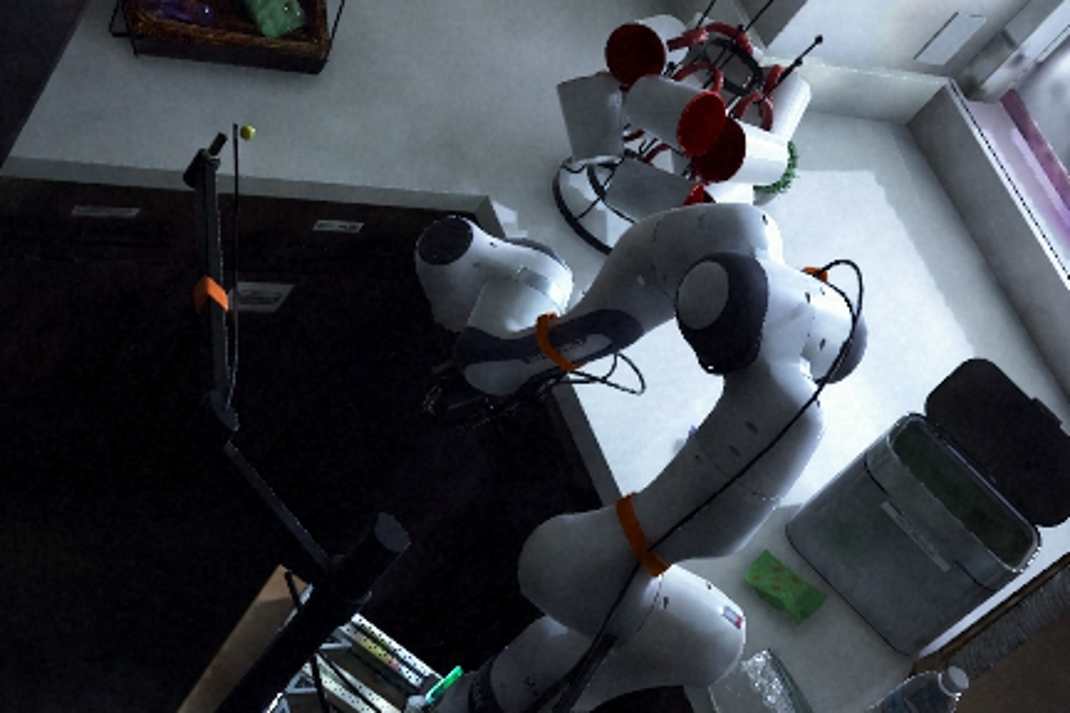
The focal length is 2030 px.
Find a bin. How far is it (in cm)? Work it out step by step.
Position in the image: (991, 469)
Edge pixels: (844, 599), (1052, 413)
Apparent span = sqrt((1052 - 844)**2 + (599 - 413)**2) = 279 px
Physical span ~ 36.0 cm
Depth = focal length * physical span / apparent span = 2030 * 36.0 / 279 = 261.9 cm
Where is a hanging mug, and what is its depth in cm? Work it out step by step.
Position in the image: (697, 117)
Edge pixels: (641, 77), (723, 123)
Apparent span = sqrt((723 - 641)**2 + (123 - 77)**2) = 94 px
Physical span ~ 12.5 cm
Depth = focal length * physical span / apparent span = 2030 * 12.5 / 94 = 269.9 cm
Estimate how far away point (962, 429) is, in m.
2.627
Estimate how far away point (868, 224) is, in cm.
329.7
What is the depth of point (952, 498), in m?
2.669
